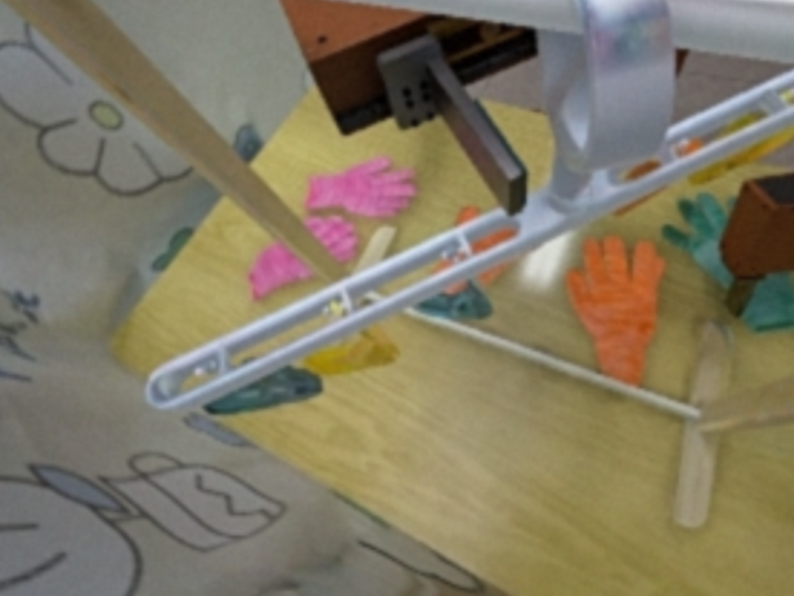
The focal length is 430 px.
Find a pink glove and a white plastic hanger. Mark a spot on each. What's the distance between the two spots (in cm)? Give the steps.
Pink glove: pixel (366, 200), depth ≈ 63.4 cm
White plastic hanger: pixel (625, 35), depth ≈ 9.3 cm
Offset across the image ≈ 15.7 cm
Depth offset = 63.4 - 9.3 = 54.1 cm
Straight-line distance = √(offset across the image² + depth offset²) = √(15.7² + 54.1²) = 56.3 cm
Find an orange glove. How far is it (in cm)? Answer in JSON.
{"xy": [631, 321], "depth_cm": 50.1}
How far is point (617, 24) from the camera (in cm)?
9.3
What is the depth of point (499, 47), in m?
0.204
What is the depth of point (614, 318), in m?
0.506
